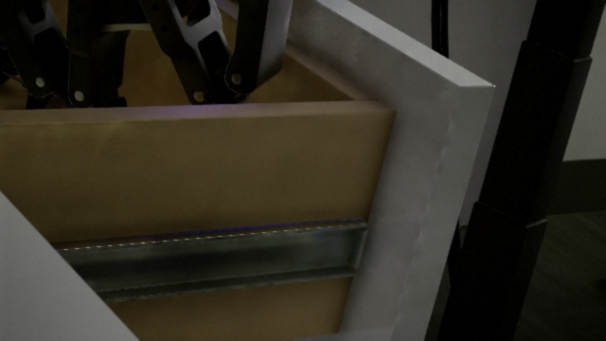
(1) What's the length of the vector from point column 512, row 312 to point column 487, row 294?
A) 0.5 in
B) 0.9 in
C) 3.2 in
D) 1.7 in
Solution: D
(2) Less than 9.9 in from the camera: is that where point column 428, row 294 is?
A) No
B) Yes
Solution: A
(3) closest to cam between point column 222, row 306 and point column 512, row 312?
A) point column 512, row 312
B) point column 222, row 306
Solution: B
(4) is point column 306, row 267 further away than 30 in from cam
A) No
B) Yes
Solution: A
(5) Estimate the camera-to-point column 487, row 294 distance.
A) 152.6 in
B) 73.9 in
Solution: B
